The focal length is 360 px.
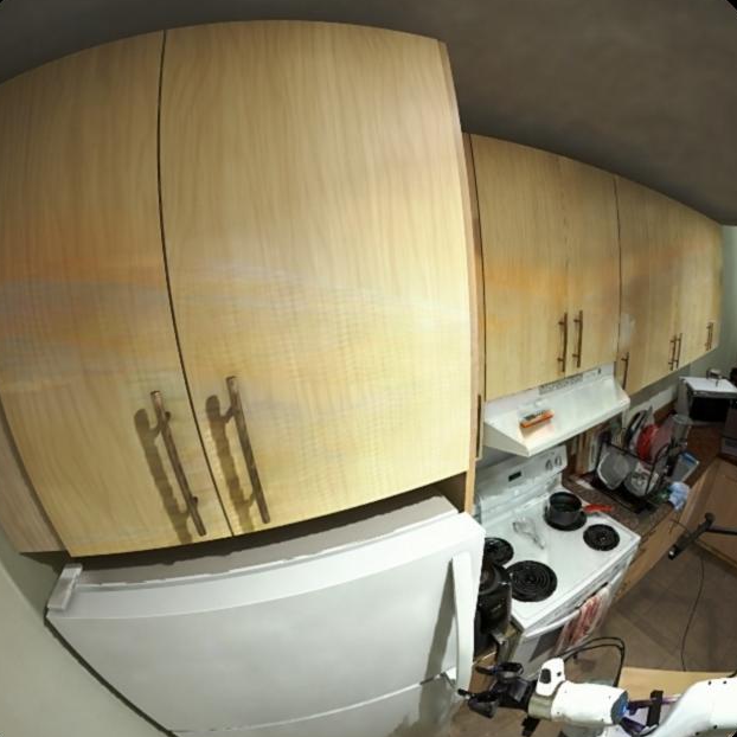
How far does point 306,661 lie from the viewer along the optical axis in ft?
1.56

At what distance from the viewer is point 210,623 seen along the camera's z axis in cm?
39.9

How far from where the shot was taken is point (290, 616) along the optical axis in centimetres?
43.9

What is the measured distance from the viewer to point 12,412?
0.31 metres

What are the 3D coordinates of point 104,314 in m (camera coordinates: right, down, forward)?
(-0.312, -0.064, 0.340)

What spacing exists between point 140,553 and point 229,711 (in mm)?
401

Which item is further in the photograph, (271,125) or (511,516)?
(511,516)

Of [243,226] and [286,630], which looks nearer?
[243,226]

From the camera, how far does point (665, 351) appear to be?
148.9 centimetres

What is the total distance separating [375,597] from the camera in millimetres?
479

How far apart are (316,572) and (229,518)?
15.4 centimetres

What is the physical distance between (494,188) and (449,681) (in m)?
1.31

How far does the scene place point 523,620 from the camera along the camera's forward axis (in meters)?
0.97

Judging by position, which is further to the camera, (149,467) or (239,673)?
(239,673)

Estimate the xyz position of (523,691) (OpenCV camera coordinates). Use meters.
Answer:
(0.297, 0.613, 0.435)

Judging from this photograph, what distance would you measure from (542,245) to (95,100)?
1160mm

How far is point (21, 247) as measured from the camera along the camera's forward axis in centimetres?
27.4
